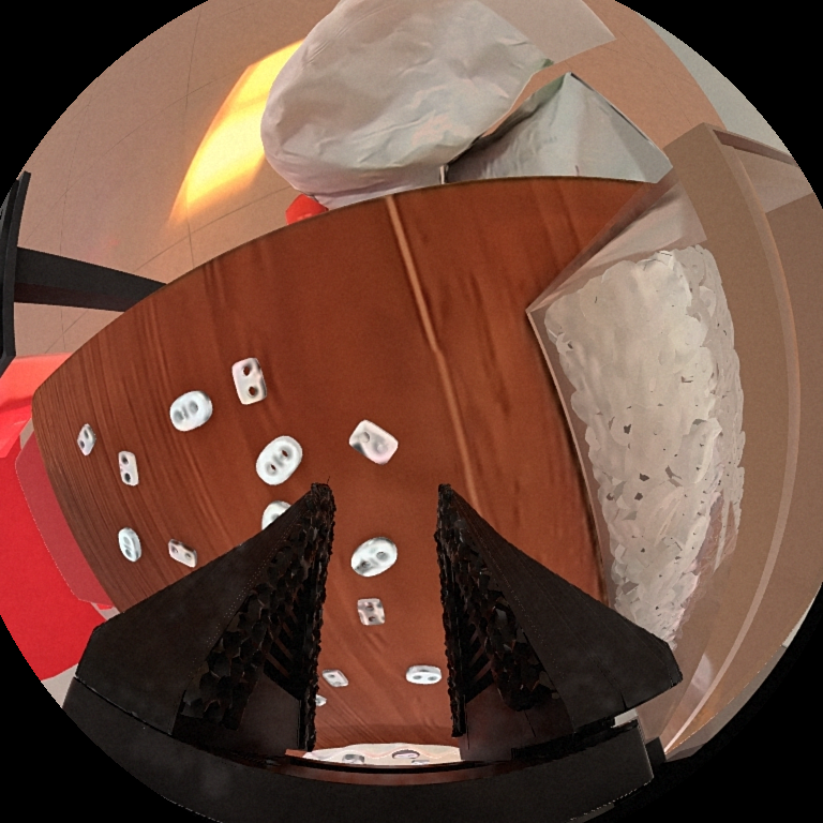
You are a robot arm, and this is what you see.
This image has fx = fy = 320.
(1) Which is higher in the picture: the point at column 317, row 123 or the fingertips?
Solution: the point at column 317, row 123
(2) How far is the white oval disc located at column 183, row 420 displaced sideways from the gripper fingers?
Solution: left 9 centimetres
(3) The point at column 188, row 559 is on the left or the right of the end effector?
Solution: left
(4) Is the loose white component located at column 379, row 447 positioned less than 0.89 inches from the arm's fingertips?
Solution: no
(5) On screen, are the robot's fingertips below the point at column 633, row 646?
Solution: no
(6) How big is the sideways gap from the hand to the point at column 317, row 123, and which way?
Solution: left 9 centimetres
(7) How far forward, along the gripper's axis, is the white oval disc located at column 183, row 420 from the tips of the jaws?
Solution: 3 centimetres
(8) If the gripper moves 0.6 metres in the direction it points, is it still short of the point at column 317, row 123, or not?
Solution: no
